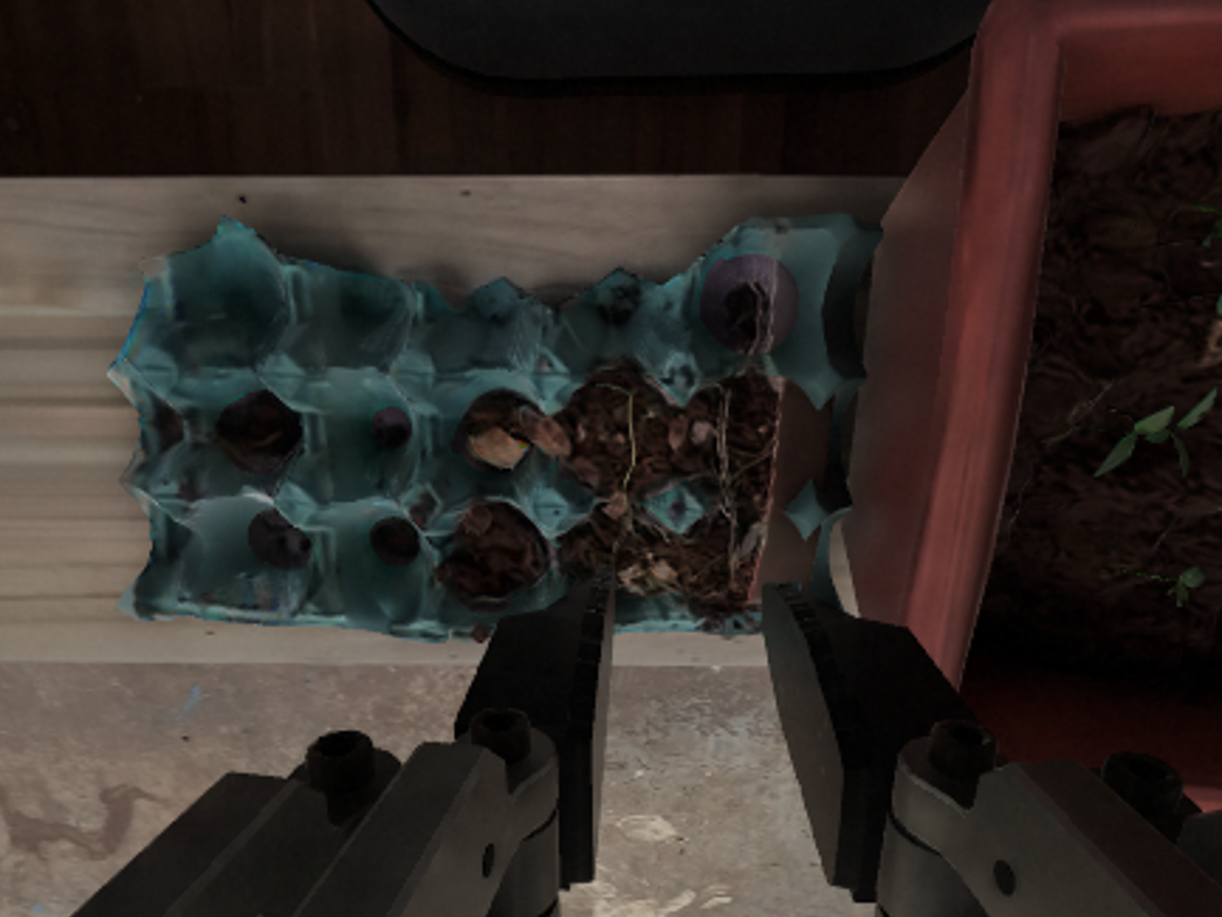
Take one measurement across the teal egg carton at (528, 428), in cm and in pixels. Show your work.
Actual size ~ 28.2 cm
Opposite edges: (141, 428), (840, 428)
Size in the image = 840 - 141 = 699 px
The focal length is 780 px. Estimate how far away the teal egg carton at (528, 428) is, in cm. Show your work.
Distance from the camera = focal length * actual size / size in the image = 780 * 28.2 / 699 = 31.5 cm
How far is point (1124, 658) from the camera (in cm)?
24.1
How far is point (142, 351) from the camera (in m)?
0.282
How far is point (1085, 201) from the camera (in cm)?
20.3
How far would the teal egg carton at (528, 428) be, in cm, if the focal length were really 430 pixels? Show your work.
Distance from the camera = focal length * actual size / size in the image = 430 * 28.2 / 699 = 17.3 cm
